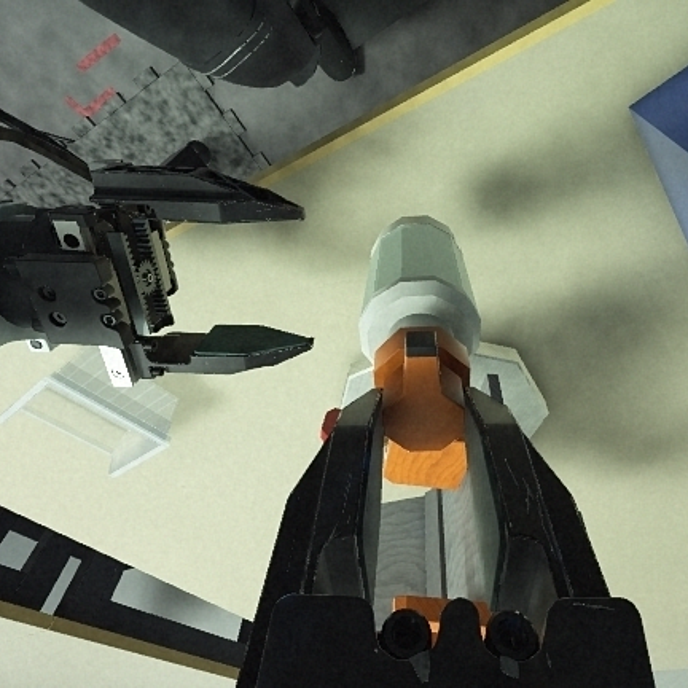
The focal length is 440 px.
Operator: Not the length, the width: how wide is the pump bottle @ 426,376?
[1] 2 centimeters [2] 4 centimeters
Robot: 2
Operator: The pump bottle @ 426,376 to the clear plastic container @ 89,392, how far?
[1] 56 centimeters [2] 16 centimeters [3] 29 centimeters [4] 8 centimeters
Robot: 3
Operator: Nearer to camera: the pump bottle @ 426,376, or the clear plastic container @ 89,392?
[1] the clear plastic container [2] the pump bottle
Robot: 2
